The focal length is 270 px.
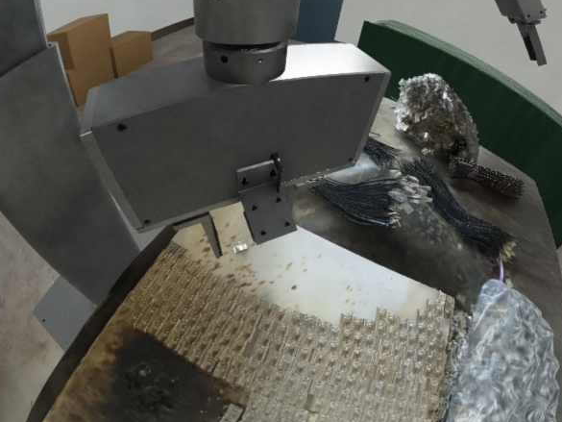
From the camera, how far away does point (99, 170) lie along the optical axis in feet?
0.35

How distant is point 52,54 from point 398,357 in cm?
48.8

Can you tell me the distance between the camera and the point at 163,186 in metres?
0.14

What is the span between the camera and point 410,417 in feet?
0.67

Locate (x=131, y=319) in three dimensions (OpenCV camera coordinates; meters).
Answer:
(-0.159, 0.115, 0.245)

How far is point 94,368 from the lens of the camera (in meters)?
0.20

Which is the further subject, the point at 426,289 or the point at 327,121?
the point at 426,289

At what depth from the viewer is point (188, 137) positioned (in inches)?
4.70

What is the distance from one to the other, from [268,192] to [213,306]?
0.533 ft

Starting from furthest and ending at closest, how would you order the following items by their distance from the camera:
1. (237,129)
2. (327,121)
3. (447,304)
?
1. (447,304)
2. (327,121)
3. (237,129)

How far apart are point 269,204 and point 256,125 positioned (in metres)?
0.05

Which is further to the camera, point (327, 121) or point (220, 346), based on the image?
point (220, 346)

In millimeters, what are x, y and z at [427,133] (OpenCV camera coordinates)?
(320, -170, 522)

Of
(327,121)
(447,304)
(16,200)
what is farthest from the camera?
(447,304)

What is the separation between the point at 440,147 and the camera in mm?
533

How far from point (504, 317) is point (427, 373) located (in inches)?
6.37

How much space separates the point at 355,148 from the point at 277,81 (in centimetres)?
9.0

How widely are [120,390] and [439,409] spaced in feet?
1.14

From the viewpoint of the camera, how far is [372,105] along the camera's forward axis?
6.10 inches

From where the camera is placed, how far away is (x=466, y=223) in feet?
1.28

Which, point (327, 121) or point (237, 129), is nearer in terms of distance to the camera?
point (237, 129)

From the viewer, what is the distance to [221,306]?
10.57 inches

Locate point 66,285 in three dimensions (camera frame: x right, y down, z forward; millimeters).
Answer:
(-639, 223, 622)
